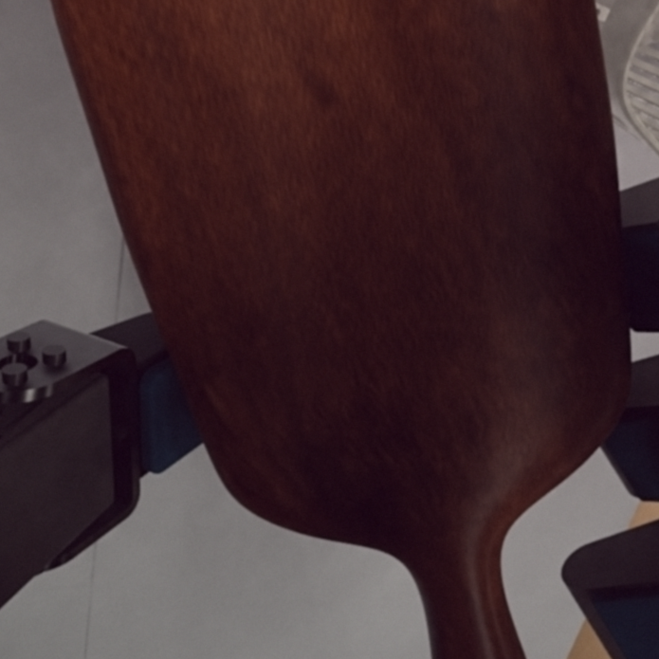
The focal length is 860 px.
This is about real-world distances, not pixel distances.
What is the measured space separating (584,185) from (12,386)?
0.319ft

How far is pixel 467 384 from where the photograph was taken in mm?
150

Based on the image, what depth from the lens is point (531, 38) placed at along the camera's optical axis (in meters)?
0.133

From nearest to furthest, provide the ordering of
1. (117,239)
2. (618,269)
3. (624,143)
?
(618,269) → (117,239) → (624,143)

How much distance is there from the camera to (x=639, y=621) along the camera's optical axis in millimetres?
172

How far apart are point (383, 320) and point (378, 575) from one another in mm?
313

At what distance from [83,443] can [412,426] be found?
0.056 metres

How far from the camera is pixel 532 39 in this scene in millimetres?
133

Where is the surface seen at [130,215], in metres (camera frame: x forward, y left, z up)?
(0.142, 0.033, 0.019)

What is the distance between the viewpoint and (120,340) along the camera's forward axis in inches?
6.32

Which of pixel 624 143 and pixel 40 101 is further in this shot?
pixel 624 143

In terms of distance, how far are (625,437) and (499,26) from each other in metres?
0.083

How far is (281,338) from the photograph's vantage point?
14.6 centimetres

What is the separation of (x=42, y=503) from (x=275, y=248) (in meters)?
0.054

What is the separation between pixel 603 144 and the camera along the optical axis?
14.3cm

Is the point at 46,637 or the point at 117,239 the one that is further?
the point at 46,637

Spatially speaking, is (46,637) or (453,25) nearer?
(453,25)

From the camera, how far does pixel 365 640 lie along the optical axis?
1.496 feet

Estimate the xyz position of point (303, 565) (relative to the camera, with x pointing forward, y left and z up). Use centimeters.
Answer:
(40.6, 1.2, -11.1)

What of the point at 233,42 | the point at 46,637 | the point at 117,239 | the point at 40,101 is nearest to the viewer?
the point at 233,42

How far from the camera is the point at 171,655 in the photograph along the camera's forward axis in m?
0.405

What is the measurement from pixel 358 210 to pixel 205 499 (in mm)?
247

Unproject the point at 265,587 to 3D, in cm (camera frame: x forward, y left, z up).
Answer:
(40.4, 3.0, -12.0)
